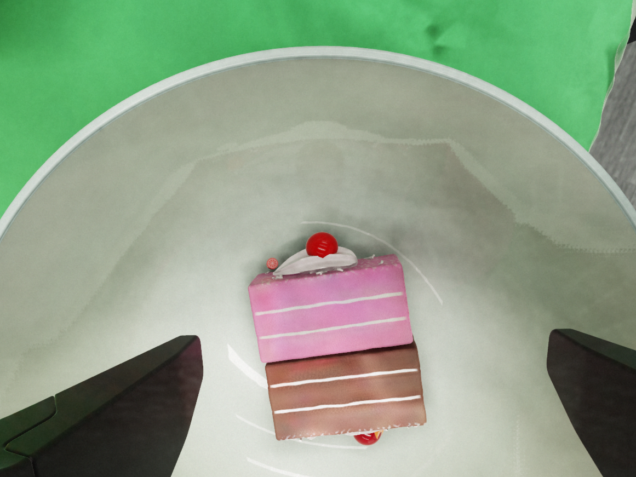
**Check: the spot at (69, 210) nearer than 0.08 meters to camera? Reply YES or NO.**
NO

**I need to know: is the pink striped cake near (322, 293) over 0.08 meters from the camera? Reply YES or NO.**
YES

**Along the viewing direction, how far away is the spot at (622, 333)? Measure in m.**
0.144 meters

